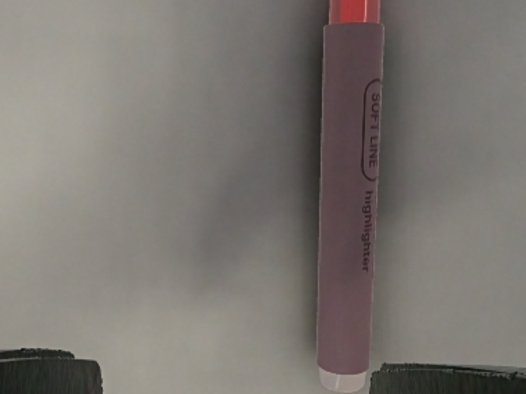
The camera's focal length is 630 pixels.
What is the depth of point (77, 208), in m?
0.13
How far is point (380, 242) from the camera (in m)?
0.14
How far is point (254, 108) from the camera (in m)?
0.13
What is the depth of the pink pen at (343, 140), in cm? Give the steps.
Real span ≈ 1.1 cm
Endpoints: (322, 140), (378, 141)
Span in the image = √((378 − 322)² + (141 − 140)²) = 56 px
Distance from the camera = focal length × real span ÷ span in the image = 630 × 1.1 ÷ 56 = 12.4 cm
